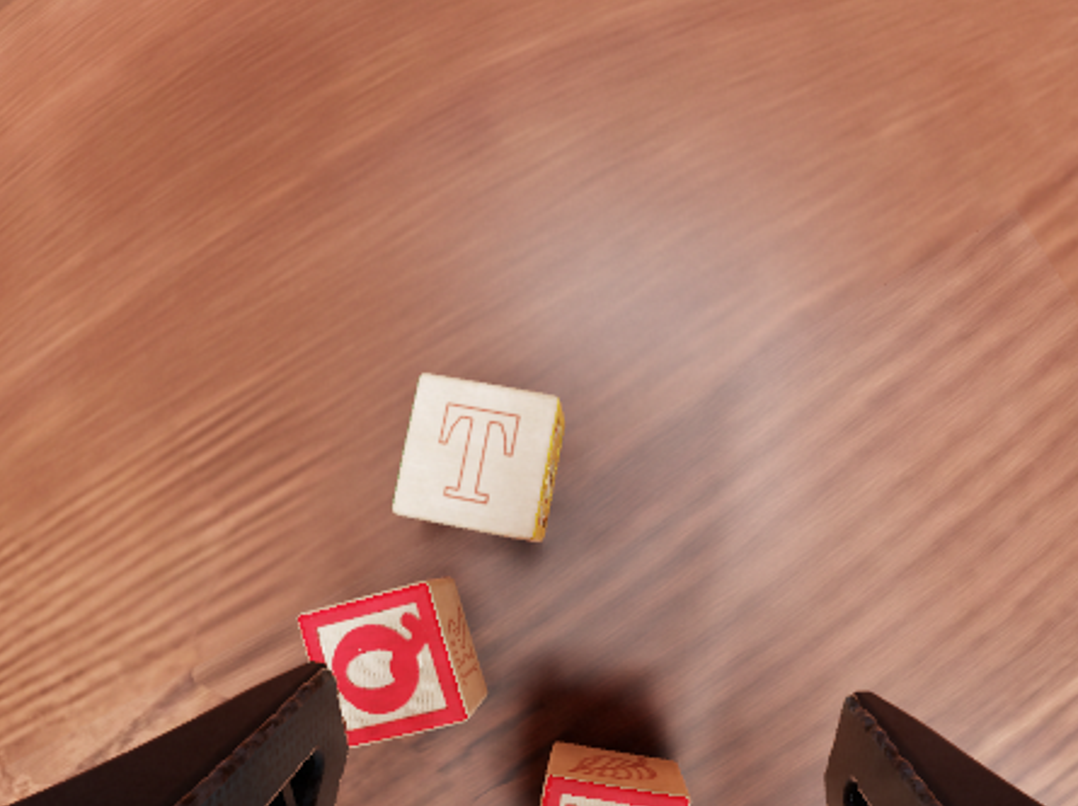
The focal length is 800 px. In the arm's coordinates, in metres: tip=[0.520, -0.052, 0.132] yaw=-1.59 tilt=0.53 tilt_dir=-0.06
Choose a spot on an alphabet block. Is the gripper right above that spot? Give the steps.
Alphabet block: at (437, 681)
Spot straight below the gripper: (593, 666)
Error right in the picture ≈ -0.031 m
Error up in the picture ≈ -0.002 m
Picture right, in the arm's axes = (cos(yaw), sin(yaw)) = (cos(-1.59), sin(-1.59)) = (-0.019, -1.000)
Picture up, in the arm's axes = (-sin(yaw), cos(yaw)) = (1.000, -0.019)
Move = error right * picture right + error up * picture up = -0.031 * (-0.019, -1.000) + (-0.002) * (1.000, -0.019) = (-0.001, 0.031) m
Goal = tip + move = (0.520, -0.052) + (-0.001, 0.031) = (0.519, -0.021) m
Length of the move = sqrt((-0.001)^2 + 0.031^2) = 0.031 m
Lined up (within 0.02 m)? 0.031 >= 0.02, so no
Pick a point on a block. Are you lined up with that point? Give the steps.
Block: at (492, 468)
Spot straight below the gripper: (593, 666)
Error right in the picture ≈ -0.022 m
Error up in the picture ≈ 0.043 m
Picture right, in the arm's axes = (cos(yaw), sin(yaw)) = (cos(-1.59), sin(-1.59)) = (-0.019, -1.000)
Picture up, in the arm's axes = (-sin(yaw), cos(yaw)) = (1.000, -0.019)
Move = error right * picture right + error up * picture up = -0.022 * (-0.019, -1.000) + 0.043 * (1.000, -0.019) = (0.043, 0.021) m
Goal = tip + move = (0.520, -0.052) + (0.043, 0.021) = (0.563, -0.031) m
Length of the move = sqrt(0.043^2 + 0.021^2) = 0.048 m
Lined up (within 0.02 m)? 0.048 >= 0.02, so no
